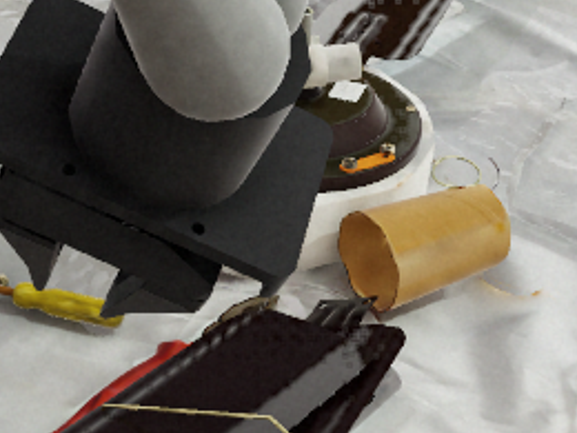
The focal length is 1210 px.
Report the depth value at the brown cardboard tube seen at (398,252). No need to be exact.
78cm

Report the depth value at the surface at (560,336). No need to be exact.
80cm

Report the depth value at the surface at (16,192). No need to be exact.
35cm

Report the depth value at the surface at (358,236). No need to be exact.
85cm

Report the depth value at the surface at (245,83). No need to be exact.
30cm

